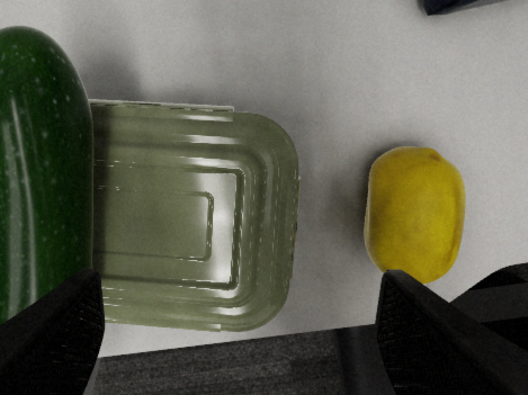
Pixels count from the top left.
According to the wrist camera, the spot at (x=43, y=167) sits relative to the claw's center line at 1.1 inches up.
According to the wrist camera, the green cucumber sits relative to the claw's center line at 0.7 inches up.
According to the wrist camera, the spot at (x=282, y=88) sits relative to the claw's center line at 1.7 inches up.
From the viewpoint of this photo, the green cucumber is 5.9 inches away.
The yellow fruit lies roughly 4.5 inches from the fingertips.
